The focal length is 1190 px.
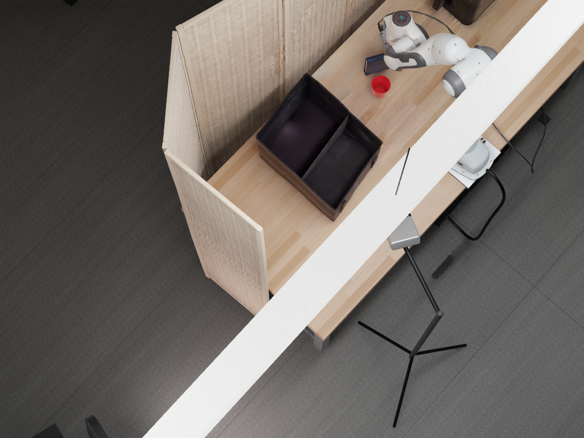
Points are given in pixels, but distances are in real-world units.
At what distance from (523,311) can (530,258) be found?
247 mm

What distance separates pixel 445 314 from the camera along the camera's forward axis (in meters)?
5.325

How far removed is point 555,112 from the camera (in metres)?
5.565

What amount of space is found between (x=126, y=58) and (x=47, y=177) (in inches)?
26.83

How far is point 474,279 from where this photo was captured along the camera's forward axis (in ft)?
17.600

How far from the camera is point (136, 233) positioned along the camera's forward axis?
542.4 cm

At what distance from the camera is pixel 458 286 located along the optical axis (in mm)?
5357

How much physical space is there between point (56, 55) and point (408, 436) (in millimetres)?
2423

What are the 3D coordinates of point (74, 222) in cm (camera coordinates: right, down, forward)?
(-99.8, 1.7, 543.8)

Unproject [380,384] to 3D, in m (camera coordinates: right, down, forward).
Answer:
(0.392, 0.733, 5.246)

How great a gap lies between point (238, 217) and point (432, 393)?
1916 mm

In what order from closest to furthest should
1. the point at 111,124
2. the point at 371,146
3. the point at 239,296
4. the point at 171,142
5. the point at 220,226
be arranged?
1. the point at 171,142
2. the point at 220,226
3. the point at 371,146
4. the point at 239,296
5. the point at 111,124

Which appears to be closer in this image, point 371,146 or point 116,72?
point 371,146

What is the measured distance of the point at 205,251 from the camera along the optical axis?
476.6 cm

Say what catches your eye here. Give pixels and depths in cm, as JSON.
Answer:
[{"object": "black organizer", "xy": [322, 153], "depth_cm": 457.8}, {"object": "red cup", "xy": [381, 90], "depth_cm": 476.2}]

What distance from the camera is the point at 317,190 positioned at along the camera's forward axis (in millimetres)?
4646

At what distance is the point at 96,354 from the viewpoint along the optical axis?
17.338 feet

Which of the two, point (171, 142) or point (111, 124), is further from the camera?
point (111, 124)
